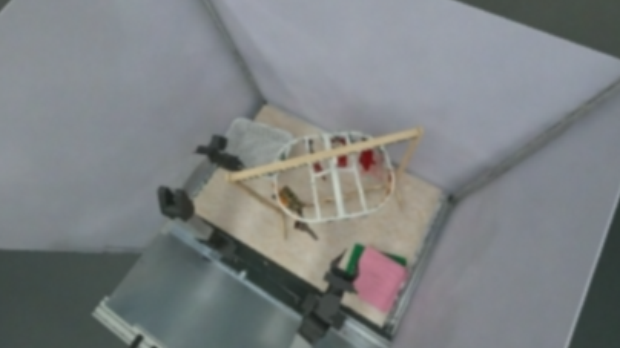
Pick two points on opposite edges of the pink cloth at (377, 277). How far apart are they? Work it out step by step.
True span ≈ 21.9 cm
Opposite edges: (365, 301), (389, 257)
Span in pixels = √((389 - 365)² + (301 - 257)²) = 50 px
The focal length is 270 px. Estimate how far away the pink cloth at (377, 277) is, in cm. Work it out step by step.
Distance from the camera = focal length · true span / span in pixels = 270 · 21.9 / 50 = 118.3 cm
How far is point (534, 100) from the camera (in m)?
0.645
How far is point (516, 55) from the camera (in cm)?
57.4
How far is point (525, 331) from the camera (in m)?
0.448
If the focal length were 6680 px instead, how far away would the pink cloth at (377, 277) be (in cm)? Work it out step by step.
Distance from the camera = focal length · true span / span in pixels = 6680 · 21.9 / 50 = 2925.8 cm
